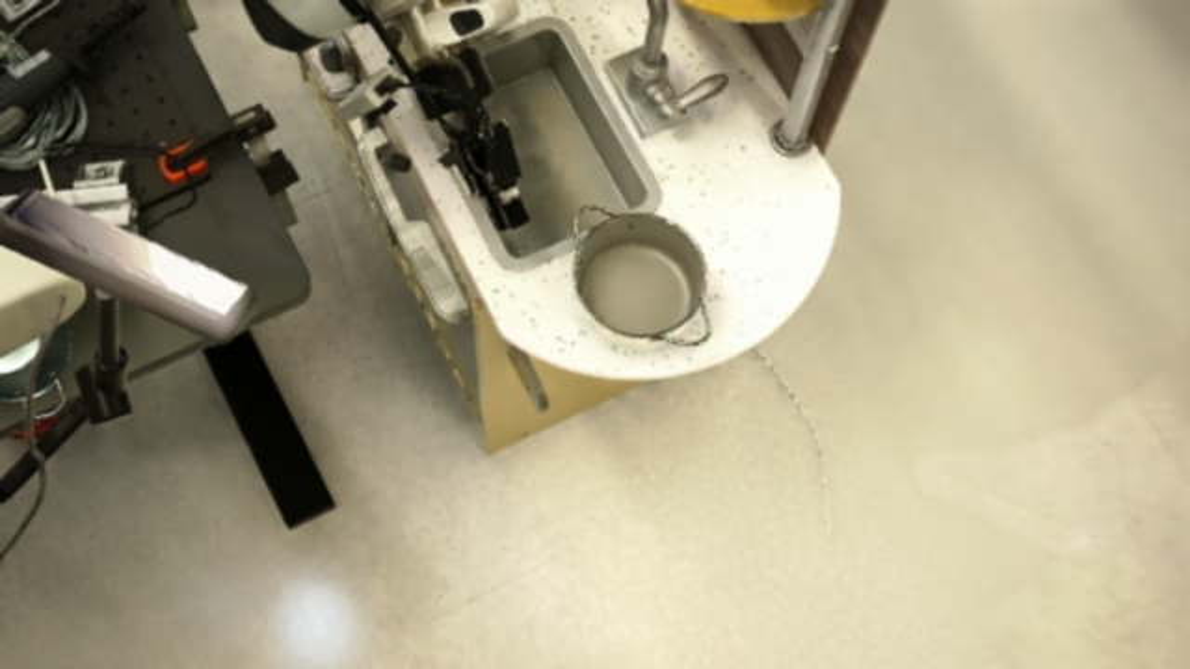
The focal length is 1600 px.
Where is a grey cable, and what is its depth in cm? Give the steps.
Position in the image: (54, 104)
Endpoints: (14, 168), (83, 102)
Span in the image = √((83 − 14)² + (168 − 102)²) = 95 px
Actual span ≈ 8.8 cm
Distance from the camera = focal length × actual span / span in the image = 1600 × 8.8 / 95 = 148.2 cm
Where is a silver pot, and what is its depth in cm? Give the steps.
Position in the image: (620, 292)
Endpoints: (572, 276), (708, 276)
Span in the image = 708 − 572 = 136 px
Actual span ≈ 13.2 cm
Distance from the camera = focal length × actual span / span in the image = 1600 × 13.2 / 136 = 155.3 cm
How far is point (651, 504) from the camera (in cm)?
210.7
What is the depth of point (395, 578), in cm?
205.8
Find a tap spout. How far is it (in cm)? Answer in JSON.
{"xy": [655, 13], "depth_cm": 151.5}
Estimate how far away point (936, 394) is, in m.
2.177
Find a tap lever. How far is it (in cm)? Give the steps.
Position in the image: (703, 91)
Endpoints: (658, 111), (717, 74)
Span in the image = √((717 − 658)² + (111 − 74)²) = 70 px
Actual span ≈ 7.0 cm
Distance from the camera = focal length × actual span / span in the image = 1600 × 7.0 / 70 = 160.0 cm
